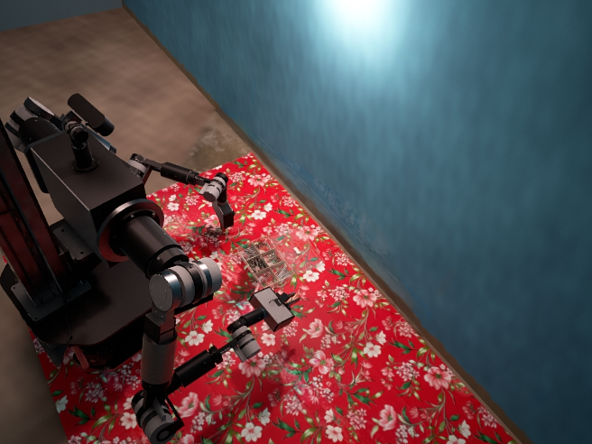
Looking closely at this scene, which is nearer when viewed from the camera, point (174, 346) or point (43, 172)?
point (174, 346)

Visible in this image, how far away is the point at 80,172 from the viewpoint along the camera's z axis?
51.55 inches

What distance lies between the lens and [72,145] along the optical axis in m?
1.280

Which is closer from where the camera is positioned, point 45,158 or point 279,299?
point 45,158

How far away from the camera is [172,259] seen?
4.015 ft

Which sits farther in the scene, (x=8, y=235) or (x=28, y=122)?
(x=28, y=122)

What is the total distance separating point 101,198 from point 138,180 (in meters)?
0.110

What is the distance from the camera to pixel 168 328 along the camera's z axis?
1199 mm

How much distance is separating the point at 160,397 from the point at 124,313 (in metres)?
0.312

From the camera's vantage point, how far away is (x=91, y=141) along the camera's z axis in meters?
1.401

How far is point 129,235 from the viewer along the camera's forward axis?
1.258m

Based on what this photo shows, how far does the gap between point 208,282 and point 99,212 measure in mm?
342

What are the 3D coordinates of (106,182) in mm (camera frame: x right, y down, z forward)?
(-518, -107, 1292)

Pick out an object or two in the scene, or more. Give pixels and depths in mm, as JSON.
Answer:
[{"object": "clear compartment box", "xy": [293, 248], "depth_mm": 2103}]

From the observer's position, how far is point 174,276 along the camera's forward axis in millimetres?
1165

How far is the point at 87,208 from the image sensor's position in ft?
4.016

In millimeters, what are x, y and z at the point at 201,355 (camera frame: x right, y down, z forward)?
(-284, 397, 1428)

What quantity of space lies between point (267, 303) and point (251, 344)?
18.4 centimetres
